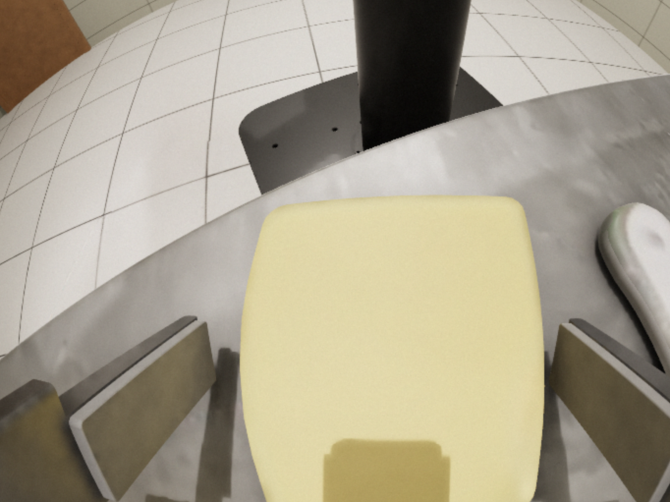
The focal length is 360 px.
Estimate how far from the lens point (622, 225) is.
Answer: 104 mm.
How distant is point (180, 248) from the gripper fingertips?
Answer: 88 mm.
Do we move right or left to line up with point (622, 225)?
Answer: Right.
